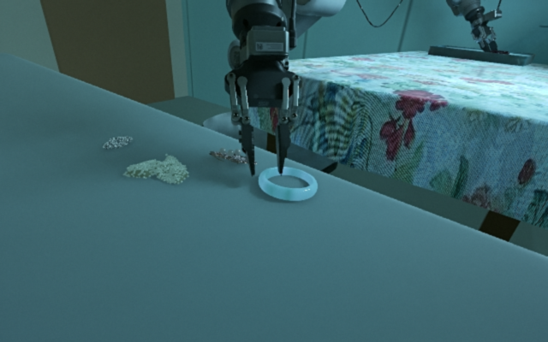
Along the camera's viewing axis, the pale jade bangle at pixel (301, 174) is 14.3 inches out.
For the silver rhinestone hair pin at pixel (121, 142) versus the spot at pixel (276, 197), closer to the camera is the spot at pixel (276, 197).
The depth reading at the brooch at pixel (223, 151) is 15.5 inches.
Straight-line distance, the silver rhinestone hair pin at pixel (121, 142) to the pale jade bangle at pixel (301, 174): 10.5 inches.
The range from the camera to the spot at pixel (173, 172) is 13.1 inches.
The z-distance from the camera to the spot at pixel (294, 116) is 13.3 inches.
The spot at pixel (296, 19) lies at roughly 42.4 inches from the camera.
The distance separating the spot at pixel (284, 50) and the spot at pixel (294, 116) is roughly 3.0 inches.
